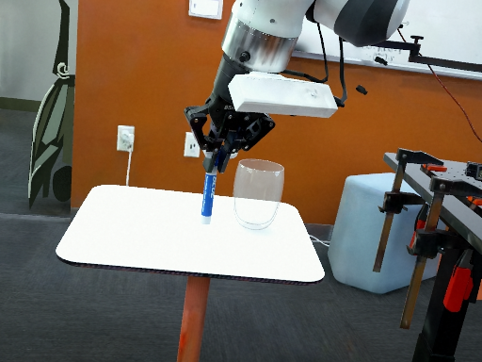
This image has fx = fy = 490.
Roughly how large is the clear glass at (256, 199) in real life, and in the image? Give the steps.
Physical span ≈ 13.2 cm
Edge pixels: (252, 229), (262, 160)
Apparent span = √((262 − 252)² + (229 − 160)²) = 70 px
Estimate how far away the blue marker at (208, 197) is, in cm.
75.9
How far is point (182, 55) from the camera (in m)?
2.192
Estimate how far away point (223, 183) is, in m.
2.397
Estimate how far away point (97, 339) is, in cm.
152.8
